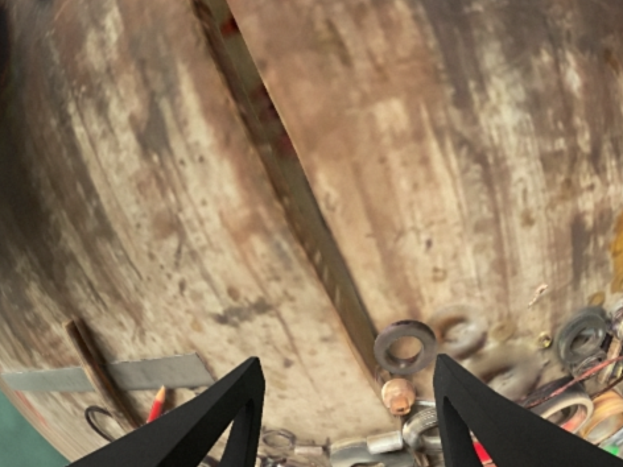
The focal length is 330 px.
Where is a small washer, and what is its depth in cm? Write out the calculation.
Location: (417, 327)
Edges: (373, 346), (436, 346)
Apparent span = 436 - 373 = 63 px
Actual span ≈ 2.9 cm
Depth = focal length · actual span / apparent span = 330 · 2.9 / 63 = 15.2 cm
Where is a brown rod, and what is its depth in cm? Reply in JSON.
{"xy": [98, 379], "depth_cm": 16.3}
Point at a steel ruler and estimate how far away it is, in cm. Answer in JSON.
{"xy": [140, 376], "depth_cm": 17.0}
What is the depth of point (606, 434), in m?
0.175
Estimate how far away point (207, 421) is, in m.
0.065
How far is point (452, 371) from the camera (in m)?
0.090
